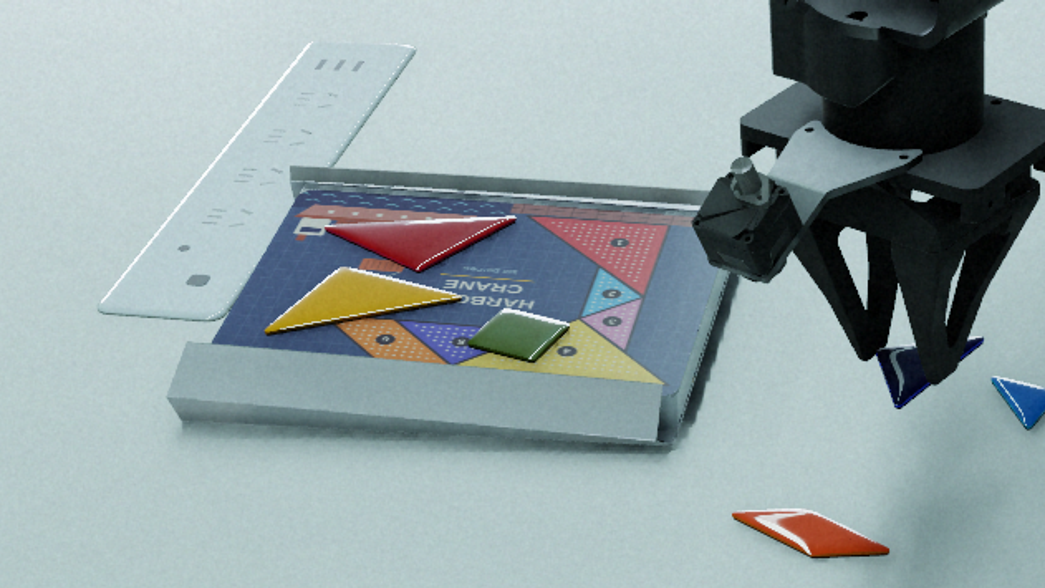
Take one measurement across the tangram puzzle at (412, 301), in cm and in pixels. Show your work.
True span ≈ 20.0 cm
Opposite edges: (240, 293), (715, 317)
Apparent span = √((715 - 240)² + (317 - 293)²) = 476 px
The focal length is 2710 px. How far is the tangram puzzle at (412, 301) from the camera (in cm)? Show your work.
Distance = focal length · true span / apparent span = 2710 · 20.0 / 476 = 113.9 cm
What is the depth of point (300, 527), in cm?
103.0
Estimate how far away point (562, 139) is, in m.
1.295
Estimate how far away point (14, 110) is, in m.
1.366
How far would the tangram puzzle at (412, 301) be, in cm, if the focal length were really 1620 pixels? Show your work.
Distance = focal length · true span / apparent span = 1620 · 20.0 / 476 = 68.1 cm
